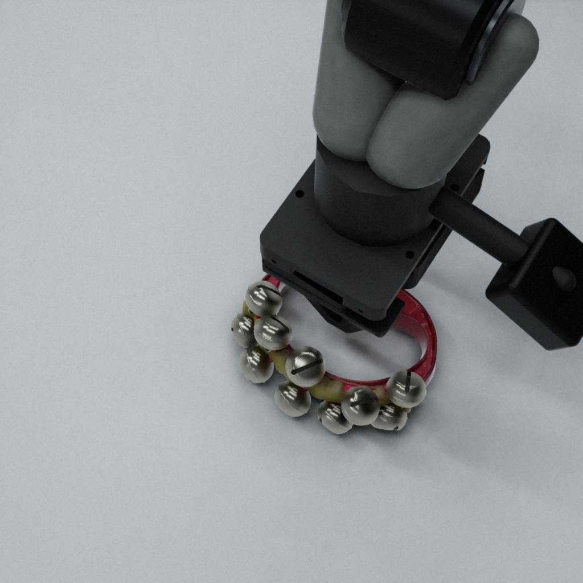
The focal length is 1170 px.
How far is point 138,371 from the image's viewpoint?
0.611m

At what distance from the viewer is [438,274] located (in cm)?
63.5

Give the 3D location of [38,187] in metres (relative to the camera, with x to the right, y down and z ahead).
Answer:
(-0.142, -0.059, 0.658)

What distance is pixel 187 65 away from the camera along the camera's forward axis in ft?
2.274

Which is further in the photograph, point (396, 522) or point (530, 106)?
point (530, 106)

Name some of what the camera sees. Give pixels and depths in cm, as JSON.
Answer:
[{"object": "handbell", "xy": [388, 407], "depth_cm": 58.2}]

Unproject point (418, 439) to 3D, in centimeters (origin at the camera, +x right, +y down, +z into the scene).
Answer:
(6.5, 7.5, 59.5)

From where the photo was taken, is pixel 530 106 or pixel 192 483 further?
pixel 530 106

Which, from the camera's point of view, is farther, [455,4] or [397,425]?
[397,425]

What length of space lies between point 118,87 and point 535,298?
12.16 inches

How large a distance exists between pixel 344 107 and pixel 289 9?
26.7 centimetres

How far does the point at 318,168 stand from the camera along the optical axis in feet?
1.619

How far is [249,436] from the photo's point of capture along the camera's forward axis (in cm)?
59.6

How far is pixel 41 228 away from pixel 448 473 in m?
0.257

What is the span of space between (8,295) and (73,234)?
0.160ft

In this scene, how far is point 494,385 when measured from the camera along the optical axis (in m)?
0.607

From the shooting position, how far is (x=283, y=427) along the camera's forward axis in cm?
59.8

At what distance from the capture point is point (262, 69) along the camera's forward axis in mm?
692
